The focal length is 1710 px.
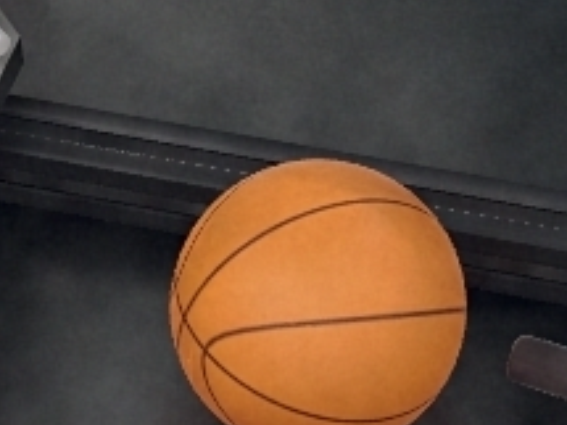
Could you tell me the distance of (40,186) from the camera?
0.432 metres

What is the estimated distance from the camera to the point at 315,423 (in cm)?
34.9

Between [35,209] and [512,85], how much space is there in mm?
134

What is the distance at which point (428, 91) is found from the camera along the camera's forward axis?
1.523ft

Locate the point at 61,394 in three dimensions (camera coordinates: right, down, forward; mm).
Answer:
(-51, 42, 396)

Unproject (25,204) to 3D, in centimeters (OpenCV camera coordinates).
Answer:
(-6.6, -0.2, 43.3)

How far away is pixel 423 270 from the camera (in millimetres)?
350

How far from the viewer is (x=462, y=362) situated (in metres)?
0.402

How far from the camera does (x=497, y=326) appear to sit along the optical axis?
1.344 feet

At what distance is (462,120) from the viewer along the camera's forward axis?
1.498 feet

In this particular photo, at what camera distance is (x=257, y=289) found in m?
0.344

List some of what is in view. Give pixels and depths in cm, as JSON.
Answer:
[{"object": "small basketball", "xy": [359, 270], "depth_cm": 34.3}]
